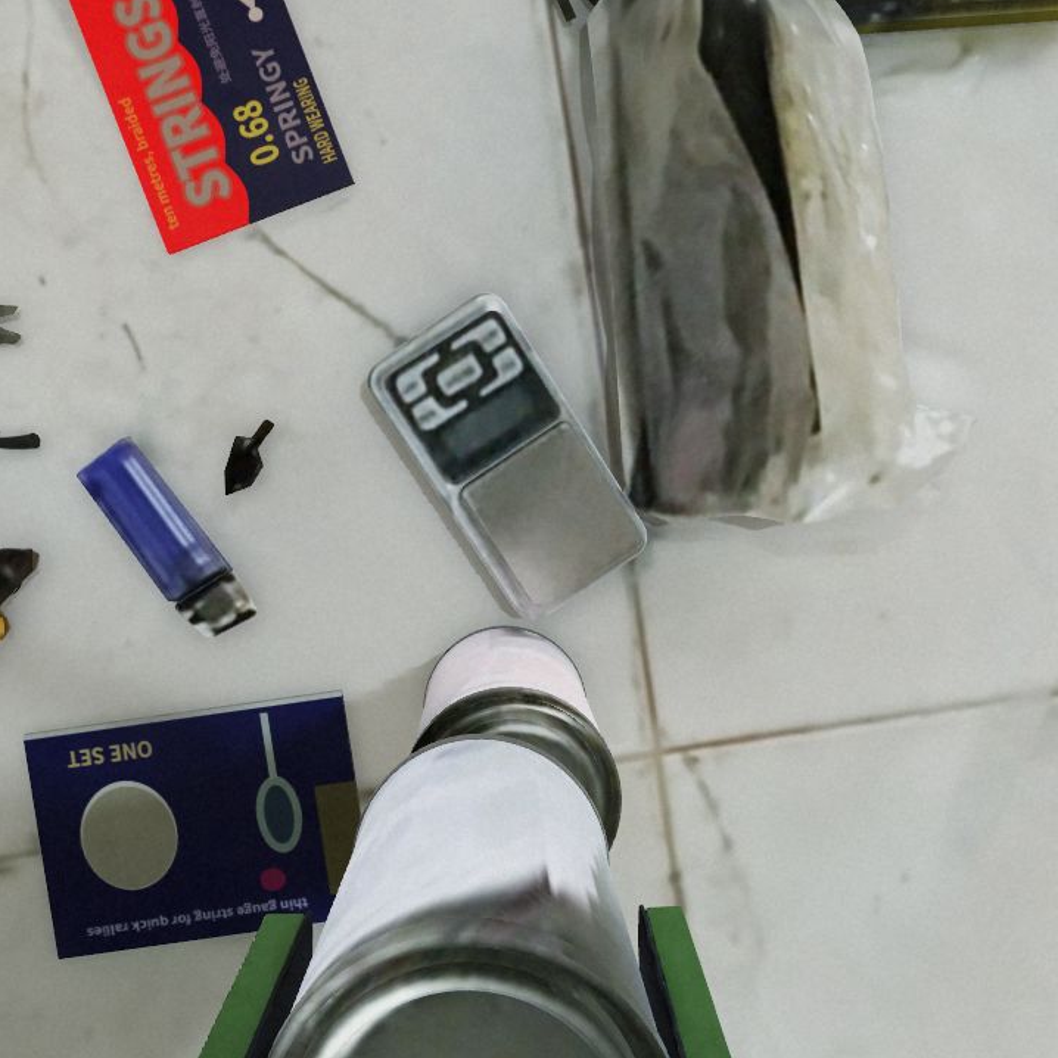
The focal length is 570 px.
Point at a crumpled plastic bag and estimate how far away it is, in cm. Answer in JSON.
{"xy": [768, 429], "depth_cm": 20.4}
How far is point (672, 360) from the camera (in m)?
0.213
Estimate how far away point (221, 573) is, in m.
0.230
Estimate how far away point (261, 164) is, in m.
0.231
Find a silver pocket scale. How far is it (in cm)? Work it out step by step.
Location: (472, 420)
Edges: (424, 328), (594, 583)
Apparent size = √((594 − 424)² + (583 − 328)²) = 306 px
Actual size ≈ 11.7 cm
Depth = focal length × actual size ÷ apparent size = 570 × 11.7 ÷ 306 = 21.8 cm
